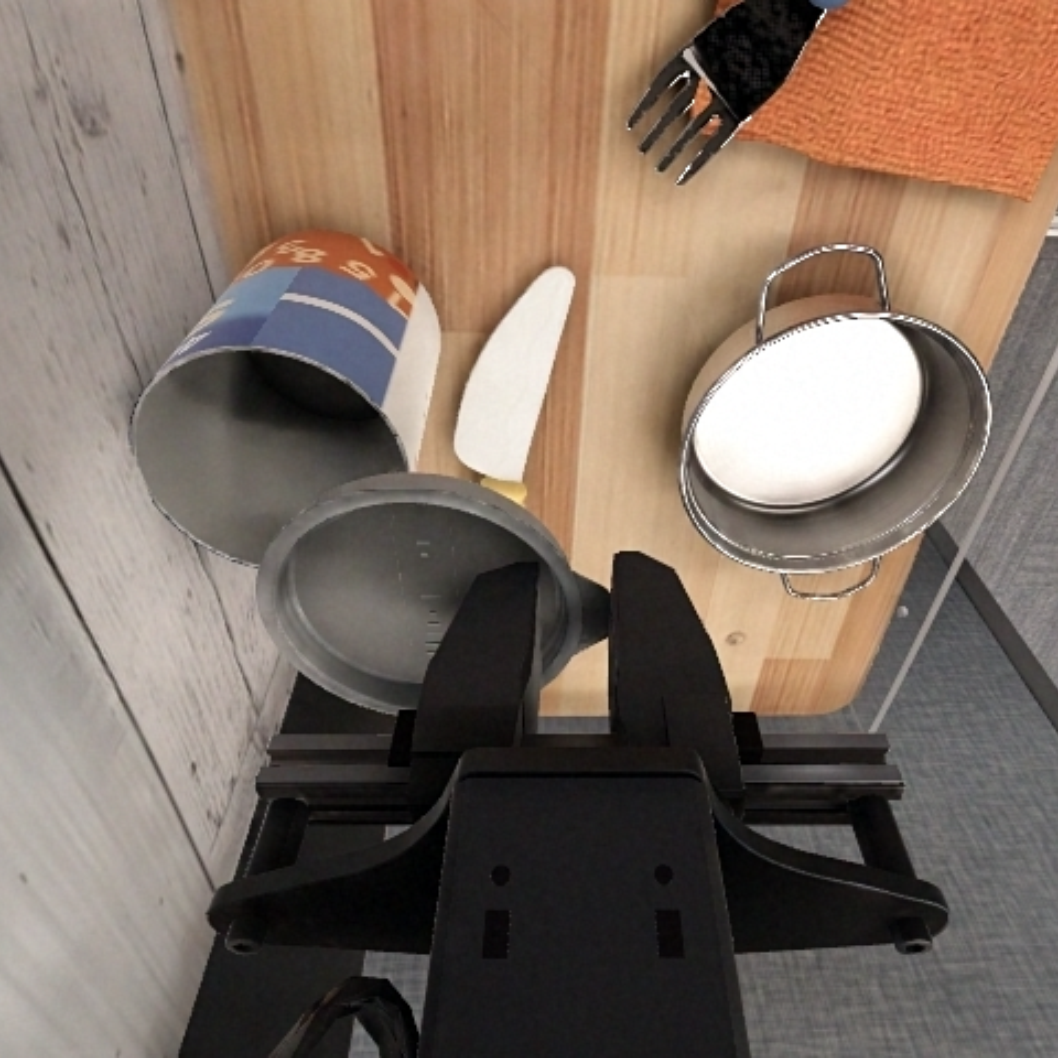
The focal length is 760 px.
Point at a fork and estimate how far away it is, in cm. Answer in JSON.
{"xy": [761, 31], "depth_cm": 18.8}
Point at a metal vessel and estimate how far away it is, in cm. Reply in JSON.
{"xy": [816, 472], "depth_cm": 27.9}
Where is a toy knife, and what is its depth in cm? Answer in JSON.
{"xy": [481, 439], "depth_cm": 25.7}
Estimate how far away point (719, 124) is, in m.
0.20
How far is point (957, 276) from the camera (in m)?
0.24
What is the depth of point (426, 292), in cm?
23.3
